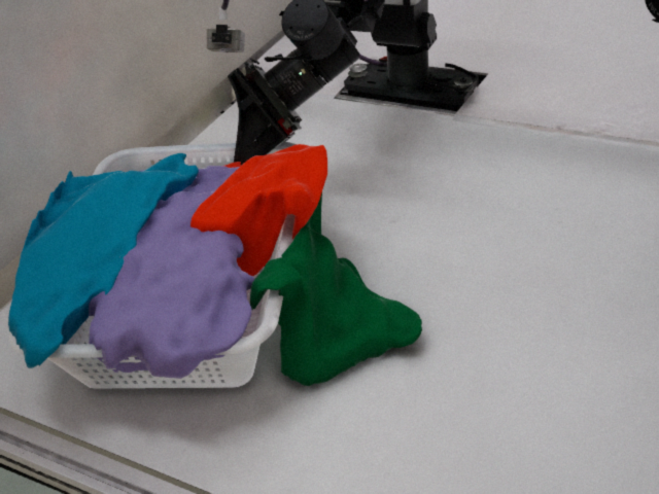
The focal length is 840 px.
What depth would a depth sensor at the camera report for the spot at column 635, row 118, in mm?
1162 millimetres
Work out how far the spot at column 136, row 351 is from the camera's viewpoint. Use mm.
756 millimetres
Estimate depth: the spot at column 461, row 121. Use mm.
1213 millimetres
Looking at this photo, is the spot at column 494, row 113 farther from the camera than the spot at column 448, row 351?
yes
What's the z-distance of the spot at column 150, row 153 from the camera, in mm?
1043 millimetres
